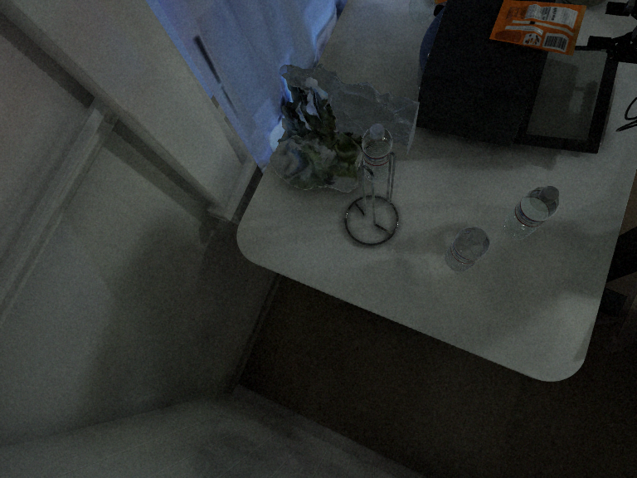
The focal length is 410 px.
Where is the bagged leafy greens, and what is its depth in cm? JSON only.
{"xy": [318, 138], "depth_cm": 93.4}
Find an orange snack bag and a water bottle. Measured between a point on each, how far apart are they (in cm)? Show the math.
Orange snack bag: at (519, 19), depth ≈ 79.5 cm
Water bottle: at (526, 222), depth ≈ 79.7 cm
Gap across the image ≈ 39.5 cm
Depth gap = 79.7 - 79.5 = 0.2 cm
Total distance = √(gap across the image² + depth gap²) = √(39.5² + 0.2²) = 39.5 cm
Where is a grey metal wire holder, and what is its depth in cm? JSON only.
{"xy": [360, 198], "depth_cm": 96.3}
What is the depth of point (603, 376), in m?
1.46
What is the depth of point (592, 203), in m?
0.90
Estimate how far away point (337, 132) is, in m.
0.94
